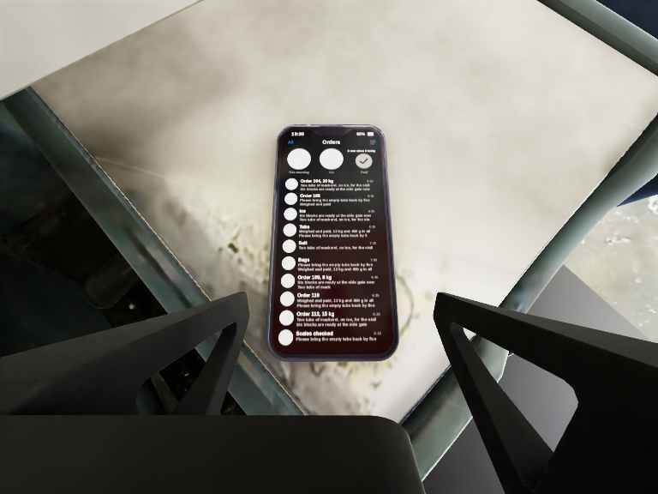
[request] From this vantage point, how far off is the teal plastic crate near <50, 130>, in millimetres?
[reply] 162mm
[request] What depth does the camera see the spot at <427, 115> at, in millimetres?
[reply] 177mm
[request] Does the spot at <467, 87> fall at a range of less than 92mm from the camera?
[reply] no
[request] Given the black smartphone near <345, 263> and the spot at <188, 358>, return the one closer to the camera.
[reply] the black smartphone near <345, 263>
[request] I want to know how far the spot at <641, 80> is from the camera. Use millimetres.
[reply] 185mm
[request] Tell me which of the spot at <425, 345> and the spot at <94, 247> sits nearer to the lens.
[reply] the spot at <425, 345>
